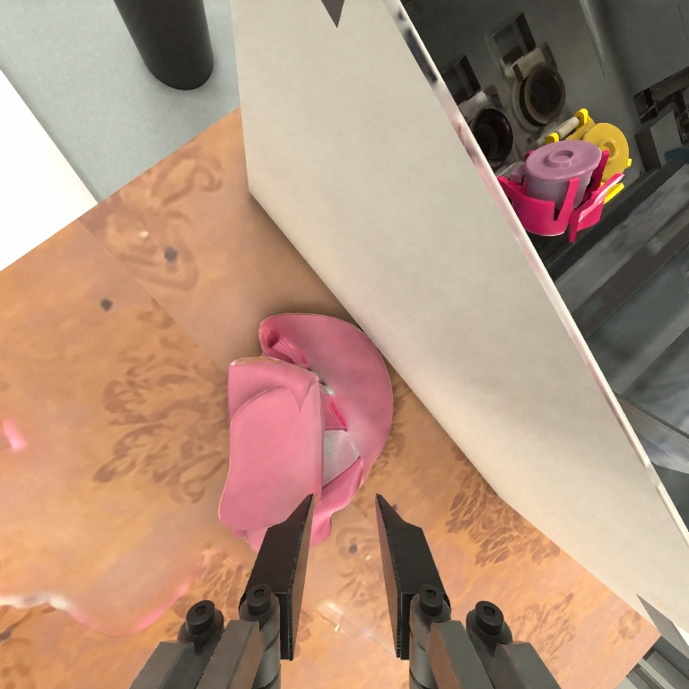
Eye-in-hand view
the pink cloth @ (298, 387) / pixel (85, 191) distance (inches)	38.4
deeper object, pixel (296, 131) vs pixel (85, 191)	pixel (85, 191)
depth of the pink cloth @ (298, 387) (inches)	7.1
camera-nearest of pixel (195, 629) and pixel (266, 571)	pixel (195, 629)
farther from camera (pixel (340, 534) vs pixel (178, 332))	pixel (340, 534)
